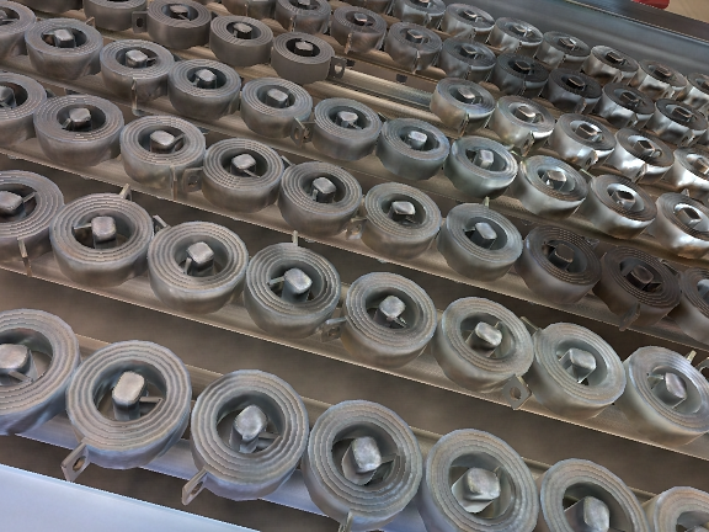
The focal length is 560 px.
Q: Give the depth of the spot at <5, 525> relative to the camera. Measure in millimeters.
A: 71mm.
Q: Distance from camera to the spot at <113, 164>: does it exceed 200mm? Return a boolean.
A: False
Q: Could you check which is nearer to the camera, the spot at <323, 346> or the spot at <693, 323>?
A: The spot at <323, 346>.
Q: Measure the straight-line distance from the spot at <186, 110> to the spot at <352, 182>. Measure in millimeters.
A: 56mm.
Q: Could you estimate how far the spot at <352, 182> is from the camera, in millimeters?
A: 150mm.
Q: Tell me how far into the scene the spot at <230, 326> sits, measured from the camera. Measure in millimeters.
A: 123mm.
Q: How far would I have to move to get from the spot at <323, 346> to the spot at <693, 323> in a straight line, in millimeters?
A: 99mm.
Q: The spot at <186, 110> — depth, in millimeters?
A: 163mm.
